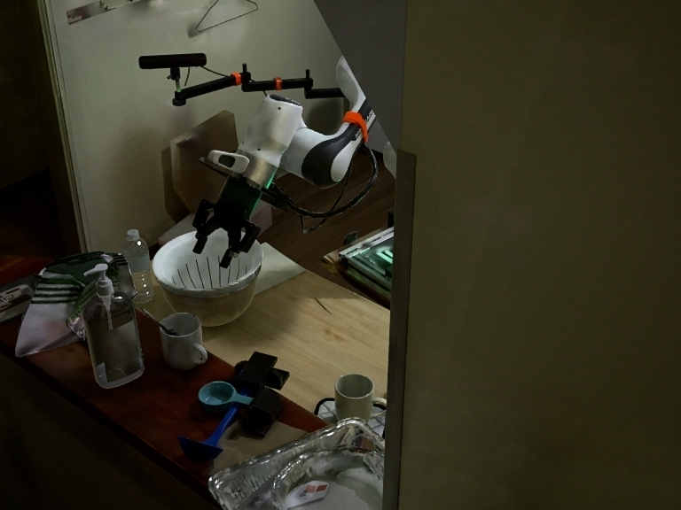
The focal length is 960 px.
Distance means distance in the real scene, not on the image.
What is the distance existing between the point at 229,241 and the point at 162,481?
1.693ft

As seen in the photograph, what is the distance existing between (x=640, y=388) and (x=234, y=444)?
0.924 meters

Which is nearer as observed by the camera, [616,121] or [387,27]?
[616,121]

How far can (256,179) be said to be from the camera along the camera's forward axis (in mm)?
1839

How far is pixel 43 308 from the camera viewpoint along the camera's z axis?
1.975m

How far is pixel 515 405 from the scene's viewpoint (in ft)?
3.888

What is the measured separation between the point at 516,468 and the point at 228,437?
0.712 metres

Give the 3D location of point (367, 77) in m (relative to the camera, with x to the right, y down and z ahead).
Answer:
(0.031, -0.207, 1.115)

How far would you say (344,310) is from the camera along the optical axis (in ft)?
7.863

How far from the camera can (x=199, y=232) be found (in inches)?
74.35

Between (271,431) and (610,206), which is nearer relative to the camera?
(610,206)

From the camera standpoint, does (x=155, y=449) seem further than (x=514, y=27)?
Yes

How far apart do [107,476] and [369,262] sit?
0.916 meters

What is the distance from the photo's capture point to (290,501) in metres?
1.654

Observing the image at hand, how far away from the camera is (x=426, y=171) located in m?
1.117

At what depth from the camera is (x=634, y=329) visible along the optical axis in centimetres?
101.9

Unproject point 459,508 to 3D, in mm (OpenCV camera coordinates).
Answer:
(168, 357, 1346)
